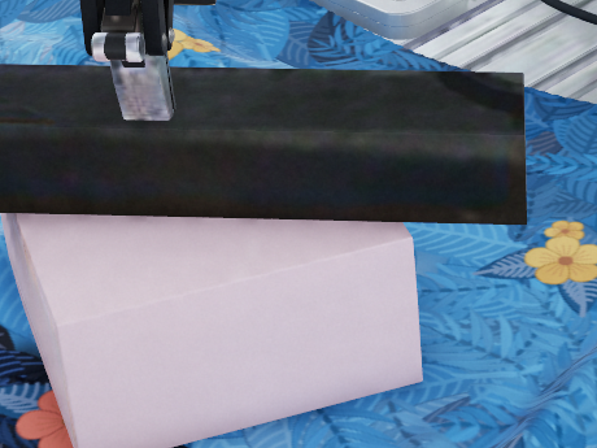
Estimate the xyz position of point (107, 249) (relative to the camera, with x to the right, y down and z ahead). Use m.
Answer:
(-0.076, 0.010, 0.844)

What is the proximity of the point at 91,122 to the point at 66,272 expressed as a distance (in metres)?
0.06

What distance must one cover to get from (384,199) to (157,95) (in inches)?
3.96

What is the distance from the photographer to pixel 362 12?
1.13m

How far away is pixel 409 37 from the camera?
111.9 centimetres

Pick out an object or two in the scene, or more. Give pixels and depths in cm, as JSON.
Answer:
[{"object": "long black block", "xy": [408, 143], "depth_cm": 82.2}, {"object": "pink box", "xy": [221, 339], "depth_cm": 83.3}]

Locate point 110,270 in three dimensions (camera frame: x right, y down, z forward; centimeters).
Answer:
(-7.3, 1.8, 83.2)

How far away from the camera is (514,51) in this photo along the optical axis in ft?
3.61

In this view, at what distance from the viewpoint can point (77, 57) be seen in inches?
43.65

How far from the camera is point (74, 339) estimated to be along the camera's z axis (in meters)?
0.81

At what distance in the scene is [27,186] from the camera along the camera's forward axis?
86.2 centimetres

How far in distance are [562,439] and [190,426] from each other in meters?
0.15

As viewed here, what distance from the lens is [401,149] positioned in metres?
0.82

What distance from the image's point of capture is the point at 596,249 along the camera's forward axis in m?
0.94
